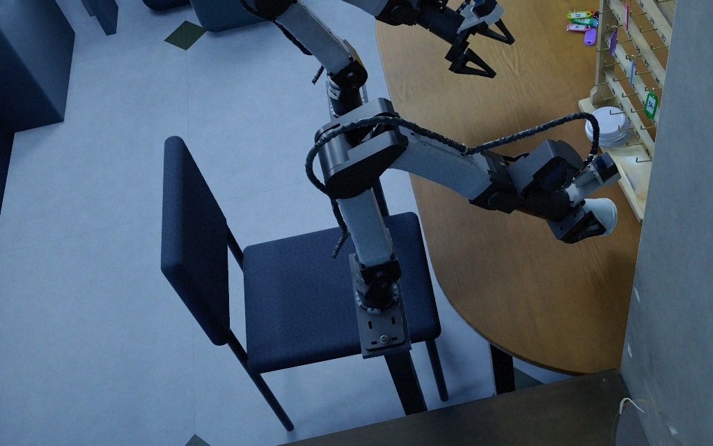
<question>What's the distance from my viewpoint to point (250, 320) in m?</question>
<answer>1.81 m.</answer>
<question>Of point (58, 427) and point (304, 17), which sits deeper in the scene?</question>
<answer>Point (58, 427).</answer>
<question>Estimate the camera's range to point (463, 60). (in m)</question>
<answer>1.55 m.</answer>
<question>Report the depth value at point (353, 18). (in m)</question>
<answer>2.93 m.</answer>
